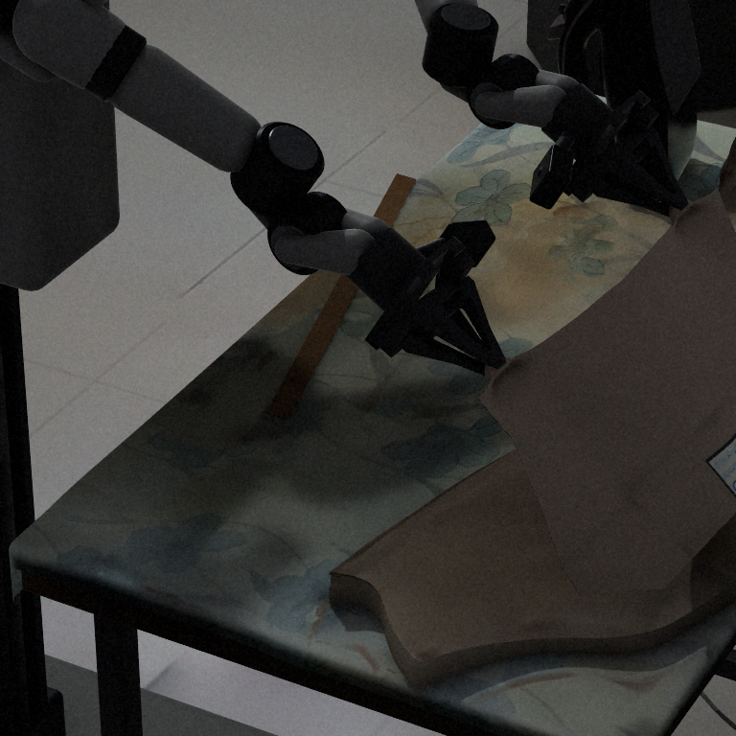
The camera is separated from the brown wooden ruler near (300, 363) by 9.3 feet.
The camera's distance to the flat brown sheet near (591, 461) comes out to 7.8 feet.
From the lens, point (567, 262) is about 9.8 feet away.
